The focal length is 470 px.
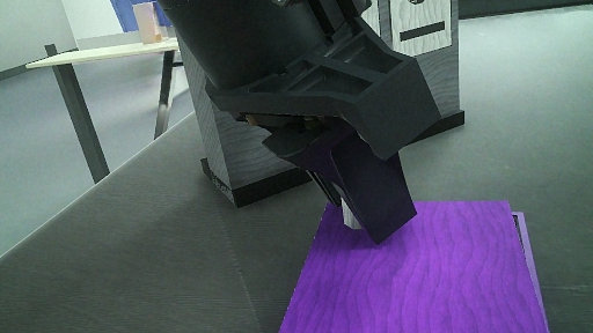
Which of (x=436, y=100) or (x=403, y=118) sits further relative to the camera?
(x=436, y=100)

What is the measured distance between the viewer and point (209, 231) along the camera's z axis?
30.9 cm

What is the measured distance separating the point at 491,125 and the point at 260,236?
0.23 meters

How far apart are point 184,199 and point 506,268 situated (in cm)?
24.5

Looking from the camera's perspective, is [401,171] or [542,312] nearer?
[542,312]

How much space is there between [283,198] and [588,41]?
0.51 m

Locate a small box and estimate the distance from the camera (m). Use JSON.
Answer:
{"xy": [153, 21], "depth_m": 1.342}

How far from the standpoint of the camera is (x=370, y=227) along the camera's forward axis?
0.20 meters

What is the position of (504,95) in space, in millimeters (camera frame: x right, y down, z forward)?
(207, -71, 465)

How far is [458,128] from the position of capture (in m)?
0.40

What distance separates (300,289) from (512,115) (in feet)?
1.01

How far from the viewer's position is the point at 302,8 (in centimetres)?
15.7

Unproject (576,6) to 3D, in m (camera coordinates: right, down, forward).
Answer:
(0.507, -0.291, 0.849)

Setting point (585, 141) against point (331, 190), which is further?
point (585, 141)

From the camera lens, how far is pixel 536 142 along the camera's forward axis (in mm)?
355

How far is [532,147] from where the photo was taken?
349 mm

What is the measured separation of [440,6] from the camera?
1.206 feet

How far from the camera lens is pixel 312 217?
30.5cm
